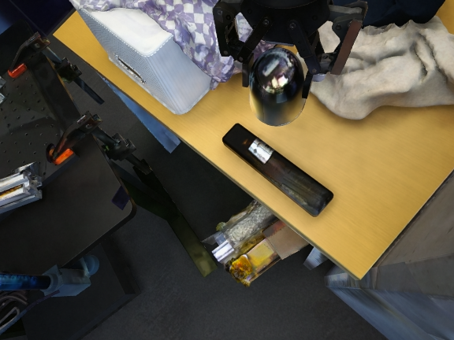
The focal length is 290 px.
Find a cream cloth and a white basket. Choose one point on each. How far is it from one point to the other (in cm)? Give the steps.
Cream cloth: at (401, 72), depth ≈ 42.4 cm
White basket: at (135, 46), depth ≈ 46.4 cm
Gap across the image ≈ 39.6 cm
Depth gap = 46.4 - 42.4 = 4.0 cm
Total distance = √(gap across the image² + depth gap²) = √(39.6² + 4.0²) = 39.8 cm
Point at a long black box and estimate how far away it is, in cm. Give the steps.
Position in the image: (251, 149)
Edges: (229, 130), (325, 206)
Size in pixels = √((325 - 229)² + (206 - 130)²) = 122 px
True size ≈ 19.6 cm
Distance = focal length × true size / size in pixels = 290 × 19.6 / 122 = 46.6 cm
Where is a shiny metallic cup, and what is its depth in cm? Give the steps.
Position in the image: (272, 80)
Edges: (277, 47), (277, 126)
Size in pixels = 126 - 47 = 79 px
True size ≈ 9.3 cm
Distance = focal length × true size / size in pixels = 290 × 9.3 / 79 = 34.1 cm
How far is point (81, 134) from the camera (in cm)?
48.4
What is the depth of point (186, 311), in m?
1.156
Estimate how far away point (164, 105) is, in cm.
60.6
